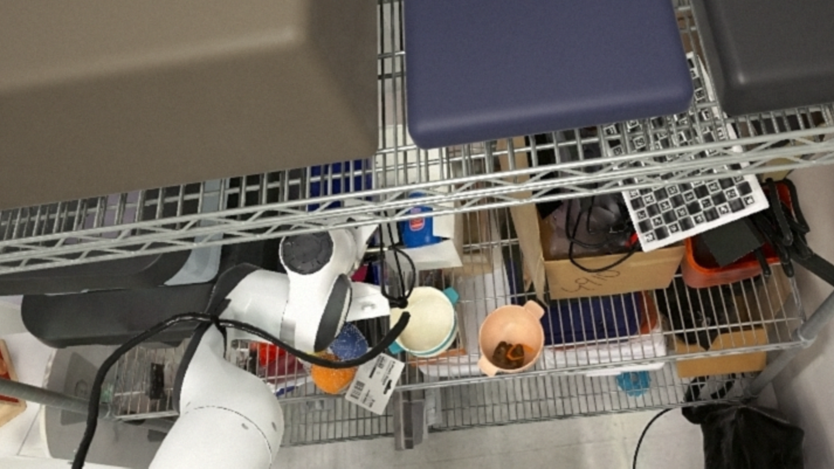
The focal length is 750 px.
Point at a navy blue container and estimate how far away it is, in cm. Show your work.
Position in the image: (592, 46)
Endpoints: (404, 60), (677, 21)
Apparent size = √((677 - 404)² + (60 - 21)²) = 276 px
True size ≈ 23.5 cm
Distance = focal length × true size / apparent size = 750 × 23.5 / 276 = 63.9 cm
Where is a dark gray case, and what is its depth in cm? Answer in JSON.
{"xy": [807, 39], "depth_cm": 57.9}
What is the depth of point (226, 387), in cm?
80.8
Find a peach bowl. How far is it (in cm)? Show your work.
Position in the image: (502, 323)
Endpoints: (510, 305), (510, 372)
Apparent size = 372 - 305 = 67 px
True size ≈ 12.4 cm
Distance = focal length × true size / apparent size = 750 × 12.4 / 67 = 138.8 cm
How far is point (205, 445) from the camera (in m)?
0.731
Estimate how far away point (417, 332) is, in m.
1.444
